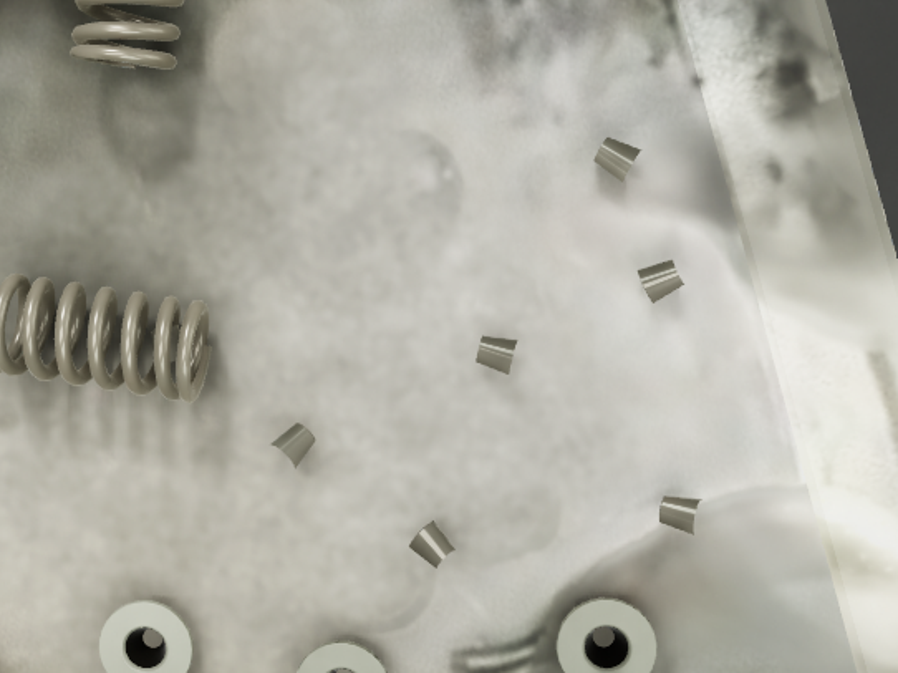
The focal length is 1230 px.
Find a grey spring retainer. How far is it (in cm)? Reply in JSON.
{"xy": [118, 630], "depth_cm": 32.3}
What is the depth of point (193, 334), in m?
0.299
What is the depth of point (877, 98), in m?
0.994
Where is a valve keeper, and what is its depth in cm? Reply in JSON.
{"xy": [487, 353], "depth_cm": 31.5}
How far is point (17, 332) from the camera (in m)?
0.323
